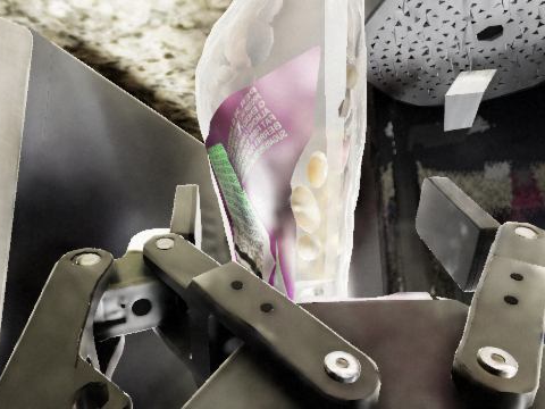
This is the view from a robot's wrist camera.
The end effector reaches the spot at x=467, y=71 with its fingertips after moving 4 inches right, 1 inch up and 3 inches forward.
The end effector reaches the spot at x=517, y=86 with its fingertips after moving 5 inches right, 1 inch up and 3 inches forward.
